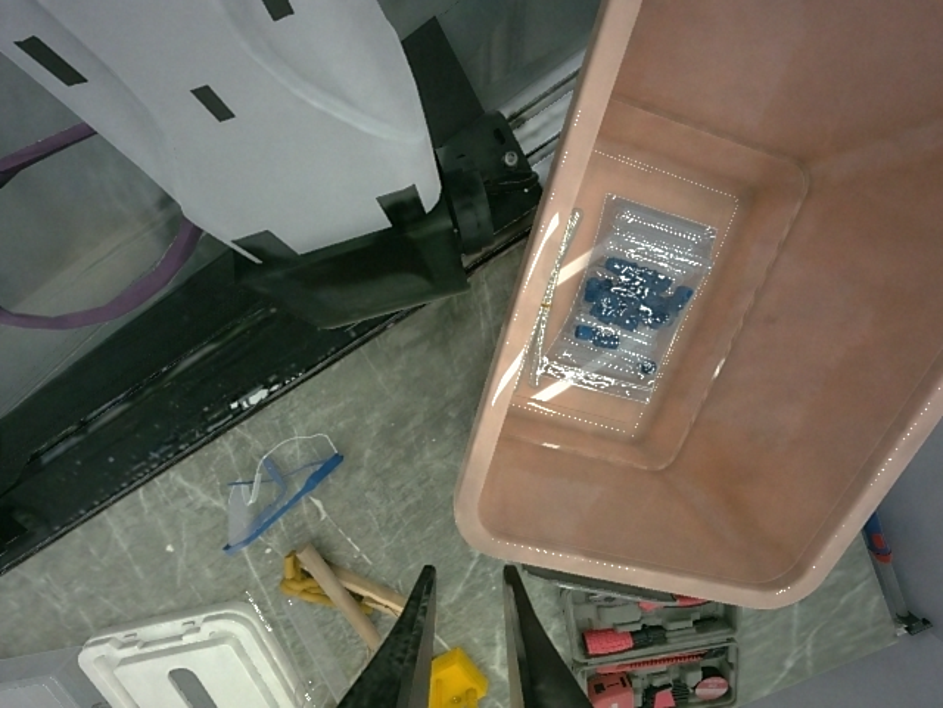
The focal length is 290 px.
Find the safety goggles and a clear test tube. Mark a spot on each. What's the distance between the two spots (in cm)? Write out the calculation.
Safety goggles: pixel (317, 456), depth ≈ 27.5 cm
Clear test tube: pixel (310, 639), depth ≈ 33.8 cm
Offset across the image ≈ 23.9 cm
Depth offset = 33.8 − 27.5 = 6.3 cm
Straight-line distance = √(offset across the image² + depth offset²) = √(23.9² + 6.3²) = 24.7 cm
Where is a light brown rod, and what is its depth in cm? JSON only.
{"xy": [345, 601], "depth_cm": 31.5}
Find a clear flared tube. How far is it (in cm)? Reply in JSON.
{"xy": [314, 688], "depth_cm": 35.3}
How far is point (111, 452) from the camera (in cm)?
29.2
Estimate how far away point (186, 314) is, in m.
0.258
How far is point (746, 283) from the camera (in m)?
0.230
